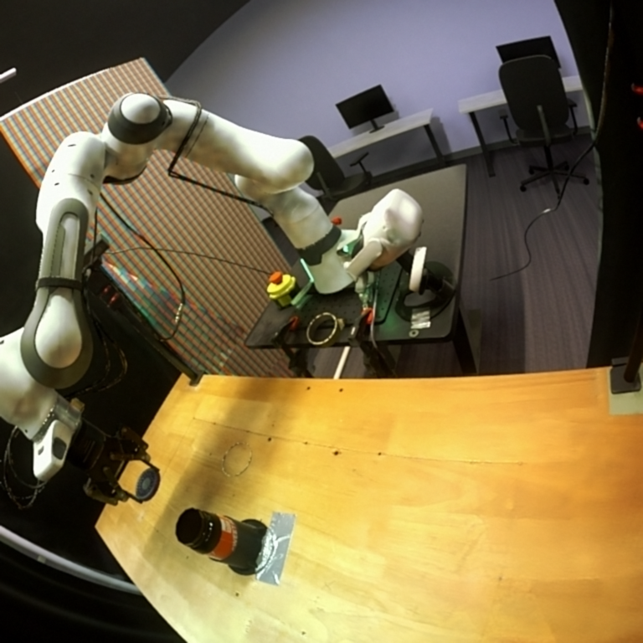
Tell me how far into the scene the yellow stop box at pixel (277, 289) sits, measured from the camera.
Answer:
92.7 cm
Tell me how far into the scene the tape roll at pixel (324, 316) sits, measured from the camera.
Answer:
76.9 cm
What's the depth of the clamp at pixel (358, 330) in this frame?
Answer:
65.3 cm
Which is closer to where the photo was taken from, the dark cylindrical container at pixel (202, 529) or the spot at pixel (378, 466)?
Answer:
the dark cylindrical container at pixel (202, 529)
